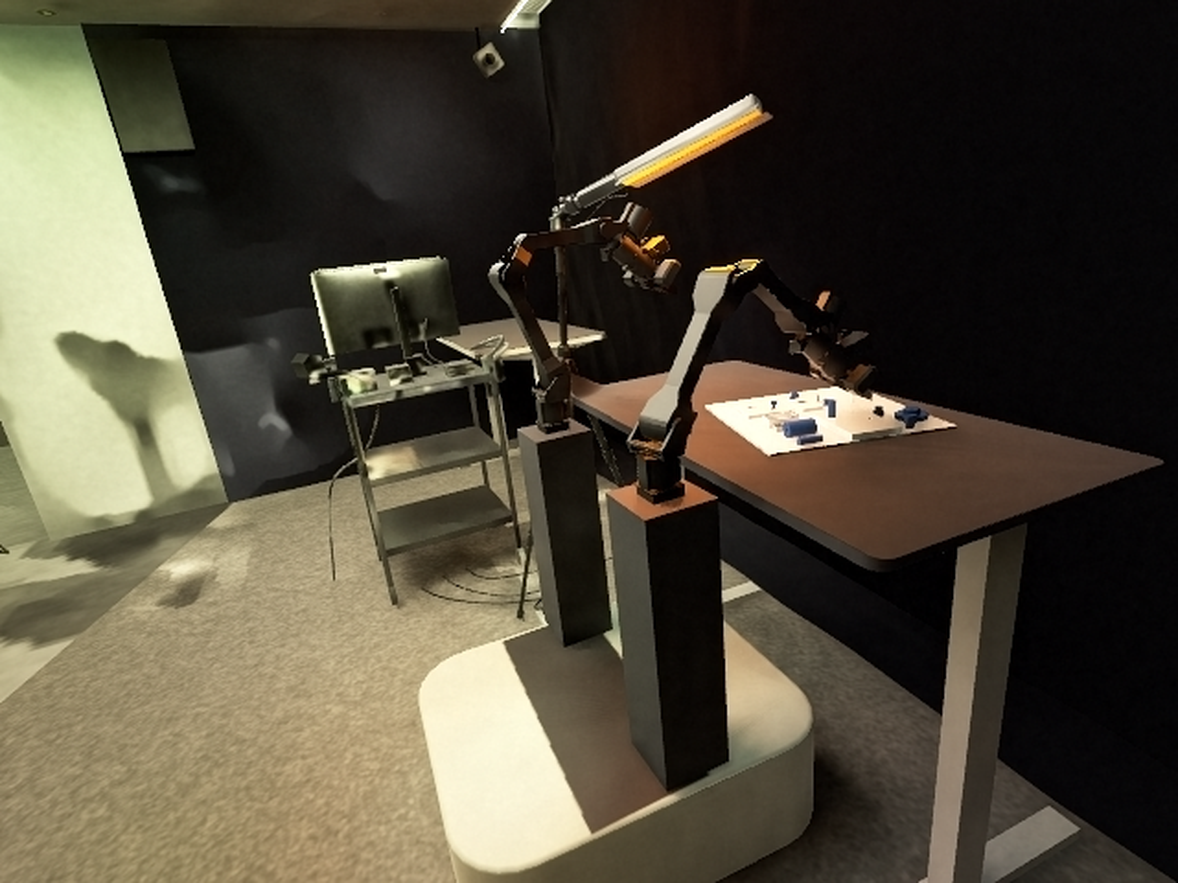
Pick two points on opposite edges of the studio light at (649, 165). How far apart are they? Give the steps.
True size ≈ 60.0 cm
Opposite edges: (550, 218), (761, 106)
Size in pixels = √((761 - 550)² + (218 - 106)²) = 239 px
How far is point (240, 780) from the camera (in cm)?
165.9
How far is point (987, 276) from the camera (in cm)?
155.3
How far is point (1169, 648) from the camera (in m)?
1.357
